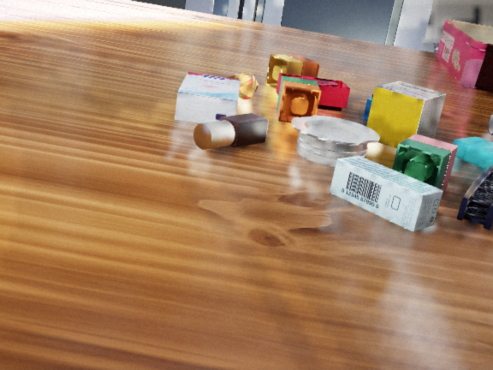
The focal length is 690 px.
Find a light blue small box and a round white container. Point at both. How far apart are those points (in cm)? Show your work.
Light blue small box: at (400, 189), depth ≈ 41.0 cm
Round white container: at (347, 137), depth ≈ 51.3 cm
Offset across the image ≈ 4.2 cm
Depth offset = 51.3 - 41.0 = 10.3 cm
Distance = sqrt(offset across the image^2 + depth offset^2) = sqrt(4.2^2 + 10.3^2) = 11.1 cm
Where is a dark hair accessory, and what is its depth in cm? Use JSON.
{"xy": [484, 193], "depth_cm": 45.2}
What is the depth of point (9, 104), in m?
0.519
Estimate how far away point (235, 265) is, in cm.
33.6
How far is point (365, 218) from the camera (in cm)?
41.8
